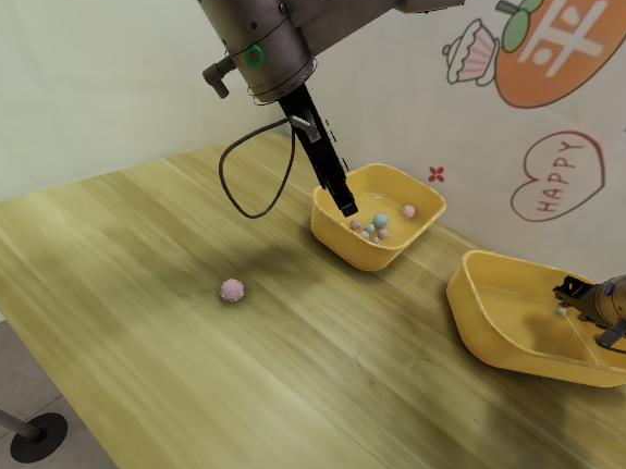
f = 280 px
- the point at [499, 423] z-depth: 0.288 m
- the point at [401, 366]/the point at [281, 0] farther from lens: the point at [401, 366]
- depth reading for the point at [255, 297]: 0.340 m
